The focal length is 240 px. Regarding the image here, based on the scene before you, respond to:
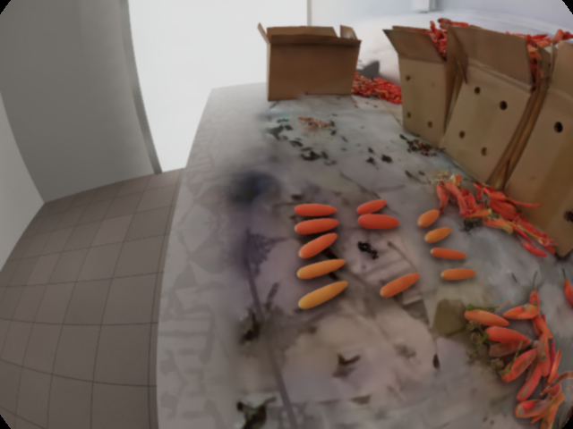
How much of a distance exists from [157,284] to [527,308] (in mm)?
1281

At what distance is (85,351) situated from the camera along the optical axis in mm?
703

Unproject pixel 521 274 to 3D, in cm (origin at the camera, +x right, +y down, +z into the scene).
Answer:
(26.8, 6.9, 17.5)

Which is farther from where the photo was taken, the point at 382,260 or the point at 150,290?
the point at 150,290

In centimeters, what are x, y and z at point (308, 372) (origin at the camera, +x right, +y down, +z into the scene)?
(1.5, 10.7, 13.9)

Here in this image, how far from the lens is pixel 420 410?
0.347 ft

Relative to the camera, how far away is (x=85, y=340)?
29.46 inches

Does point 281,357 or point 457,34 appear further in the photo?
point 457,34

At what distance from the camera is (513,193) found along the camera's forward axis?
257 millimetres

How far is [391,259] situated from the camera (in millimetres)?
214

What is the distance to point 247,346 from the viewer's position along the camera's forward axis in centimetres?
15.5

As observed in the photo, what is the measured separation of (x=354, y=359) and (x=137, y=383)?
0.986 meters

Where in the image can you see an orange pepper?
(318, 244)

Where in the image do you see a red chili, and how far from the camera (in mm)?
[493,335], 127 mm

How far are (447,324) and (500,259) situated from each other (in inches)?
5.05

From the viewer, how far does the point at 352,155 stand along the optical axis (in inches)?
15.21

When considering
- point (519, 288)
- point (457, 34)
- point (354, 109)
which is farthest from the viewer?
point (354, 109)

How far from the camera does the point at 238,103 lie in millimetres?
719

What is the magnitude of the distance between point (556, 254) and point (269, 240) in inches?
15.94
